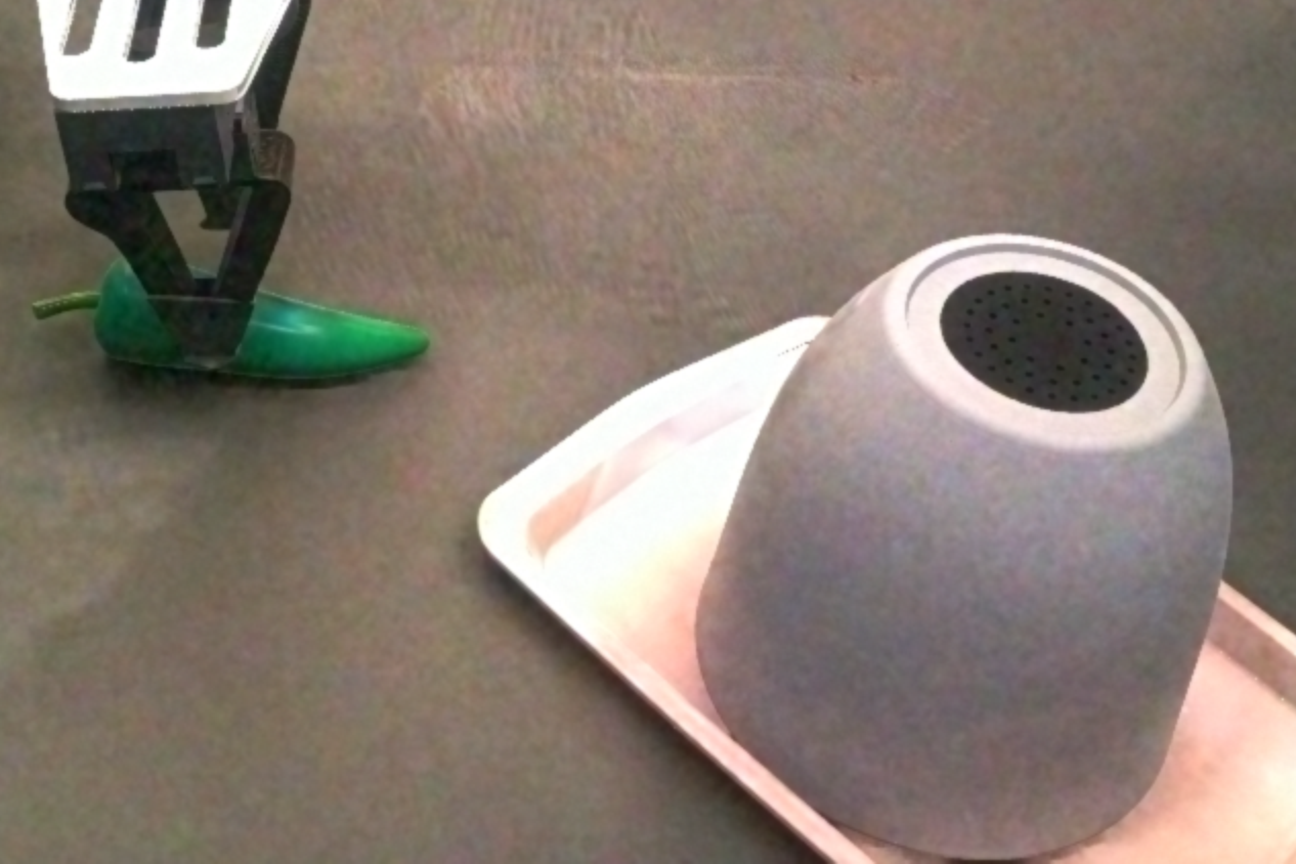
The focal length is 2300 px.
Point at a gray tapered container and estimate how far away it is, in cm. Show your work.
Location: (979, 643)
Edge pixels: (878, 839), (1076, 245)
Apparent size = sqrt((1076 - 878)^2 + (839 - 245)^2) = 626 px
Real size: about 14.7 cm
Depth = focal length * real size / apparent size = 2300 * 14.7 / 626 = 54.0 cm
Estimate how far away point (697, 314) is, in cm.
68.8
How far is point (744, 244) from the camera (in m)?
0.718
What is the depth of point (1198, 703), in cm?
59.4
